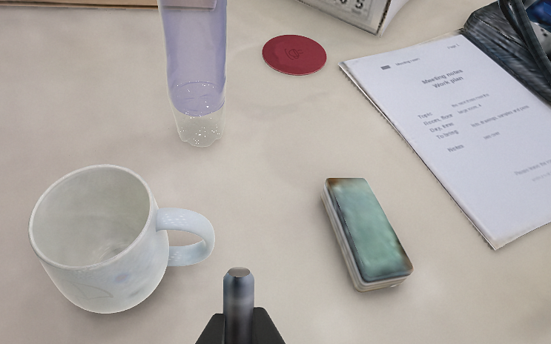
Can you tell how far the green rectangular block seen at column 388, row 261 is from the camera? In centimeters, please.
I'd say 33.2cm.

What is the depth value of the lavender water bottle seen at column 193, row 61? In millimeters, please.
Approximately 333mm.

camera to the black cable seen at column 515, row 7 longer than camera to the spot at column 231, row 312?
Yes.

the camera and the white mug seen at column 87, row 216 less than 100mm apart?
No.

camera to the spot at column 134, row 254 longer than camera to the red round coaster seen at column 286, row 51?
No.

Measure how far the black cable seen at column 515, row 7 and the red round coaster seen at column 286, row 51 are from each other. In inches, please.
It's about 13.1in.

